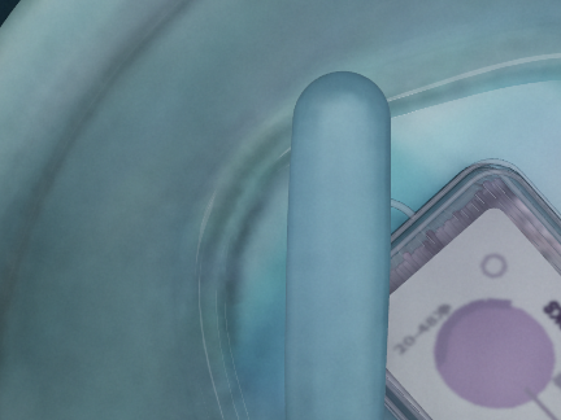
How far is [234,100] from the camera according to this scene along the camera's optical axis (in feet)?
0.800

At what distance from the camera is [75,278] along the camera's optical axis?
220 millimetres

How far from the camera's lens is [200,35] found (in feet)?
0.668

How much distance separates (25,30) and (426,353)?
0.124 metres

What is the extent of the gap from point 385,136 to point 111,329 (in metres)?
0.117

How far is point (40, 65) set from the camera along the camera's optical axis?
16.8 cm

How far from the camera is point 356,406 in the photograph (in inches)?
5.76

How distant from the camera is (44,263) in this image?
0.661ft

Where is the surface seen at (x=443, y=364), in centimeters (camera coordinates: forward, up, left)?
(23.8, -3.8, -3.9)

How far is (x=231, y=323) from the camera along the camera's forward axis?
0.266 metres

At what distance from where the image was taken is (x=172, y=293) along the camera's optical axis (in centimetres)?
26.2

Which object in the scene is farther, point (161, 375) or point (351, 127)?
point (161, 375)

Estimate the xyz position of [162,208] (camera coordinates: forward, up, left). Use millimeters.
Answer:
(251, 0, 30)

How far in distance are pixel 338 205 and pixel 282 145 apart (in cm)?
12.0

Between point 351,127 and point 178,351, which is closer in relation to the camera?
point 351,127

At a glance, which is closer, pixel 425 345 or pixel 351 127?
pixel 351 127

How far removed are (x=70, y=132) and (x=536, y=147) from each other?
0.424 ft
